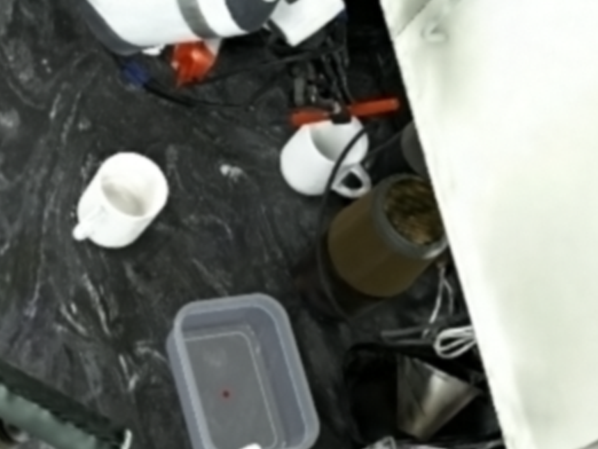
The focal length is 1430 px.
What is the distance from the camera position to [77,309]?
1528 mm

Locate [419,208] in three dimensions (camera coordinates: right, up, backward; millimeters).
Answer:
(127, 17, -1513)

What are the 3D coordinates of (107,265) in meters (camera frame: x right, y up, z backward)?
(-0.211, -0.045, -1.566)

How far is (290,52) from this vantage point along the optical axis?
140.3cm

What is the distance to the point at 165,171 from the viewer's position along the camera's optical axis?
1.649m

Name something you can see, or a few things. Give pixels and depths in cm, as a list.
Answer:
- white mug [118,213]: 149.6 cm
- clear plastic container [247,338]: 160.1 cm

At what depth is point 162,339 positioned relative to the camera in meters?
1.557

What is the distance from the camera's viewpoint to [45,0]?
5.500 feet

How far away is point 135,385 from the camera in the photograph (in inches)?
59.85

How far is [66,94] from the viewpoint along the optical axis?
5.364 feet

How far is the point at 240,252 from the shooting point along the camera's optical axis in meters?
1.646
